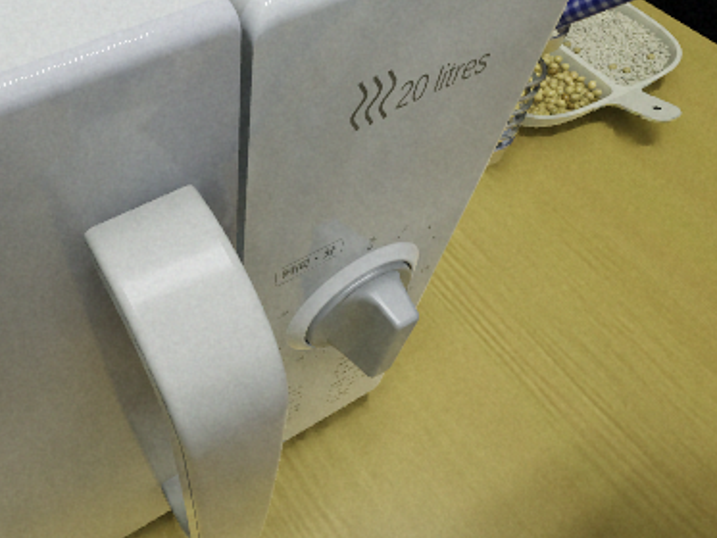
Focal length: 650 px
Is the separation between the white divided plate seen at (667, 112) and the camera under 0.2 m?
no
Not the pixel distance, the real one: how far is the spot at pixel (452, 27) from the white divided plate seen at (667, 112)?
The actual distance between the spot at pixel (452, 27) and the white divided plate seen at (667, 112) is close to 0.368 m.
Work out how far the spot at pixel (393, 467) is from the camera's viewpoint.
The z-distance from the camera to the spot at pixel (393, 467) is 0.317 m.
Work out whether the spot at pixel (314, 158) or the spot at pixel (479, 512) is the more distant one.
Comparing the spot at pixel (479, 512) and the spot at pixel (314, 158), the more distant object is the spot at pixel (479, 512).
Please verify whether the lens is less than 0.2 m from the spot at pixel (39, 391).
yes
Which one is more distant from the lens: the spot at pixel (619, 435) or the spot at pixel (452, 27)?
Comparing the spot at pixel (452, 27) and the spot at pixel (619, 435), the more distant object is the spot at pixel (619, 435).
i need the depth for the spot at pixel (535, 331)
Measured from the camera, the spot at pixel (535, 331) is 0.374 m away.
